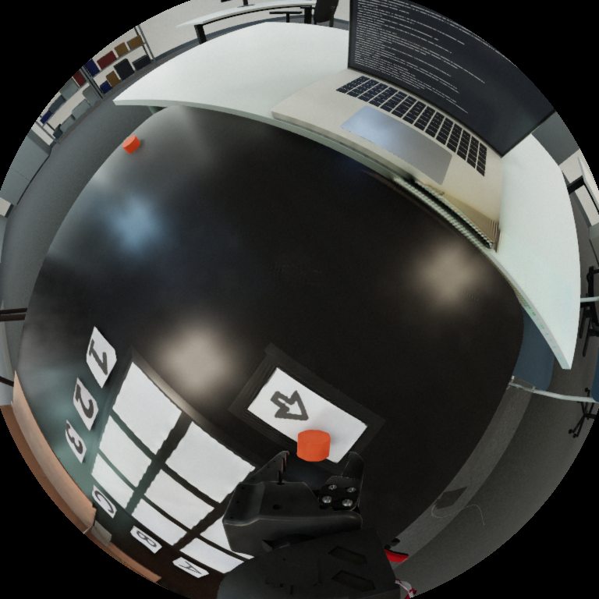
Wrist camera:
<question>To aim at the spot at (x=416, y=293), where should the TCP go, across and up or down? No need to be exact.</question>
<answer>0.12 m to the right, 0.14 m up</answer>
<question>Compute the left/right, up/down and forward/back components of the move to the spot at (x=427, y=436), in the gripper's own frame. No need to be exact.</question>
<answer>0.14 m to the right, 0.02 m down, 0.04 m forward</answer>
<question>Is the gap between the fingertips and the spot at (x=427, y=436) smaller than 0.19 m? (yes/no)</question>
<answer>Yes</answer>
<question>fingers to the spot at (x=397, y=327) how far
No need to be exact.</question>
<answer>0.15 m</answer>
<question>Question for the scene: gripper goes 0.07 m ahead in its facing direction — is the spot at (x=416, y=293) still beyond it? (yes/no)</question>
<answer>No</answer>
